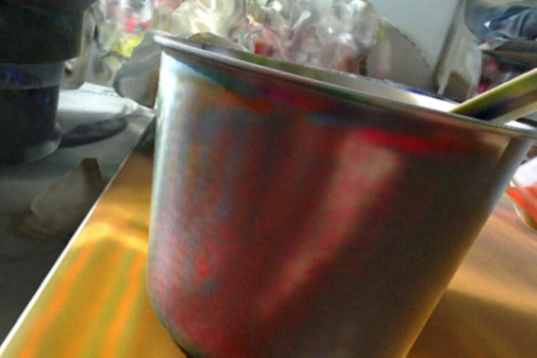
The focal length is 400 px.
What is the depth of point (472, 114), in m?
0.088
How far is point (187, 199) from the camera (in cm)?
10.5
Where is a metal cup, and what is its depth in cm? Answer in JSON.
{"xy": [319, 173], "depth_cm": 8.6}
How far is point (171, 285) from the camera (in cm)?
11.6
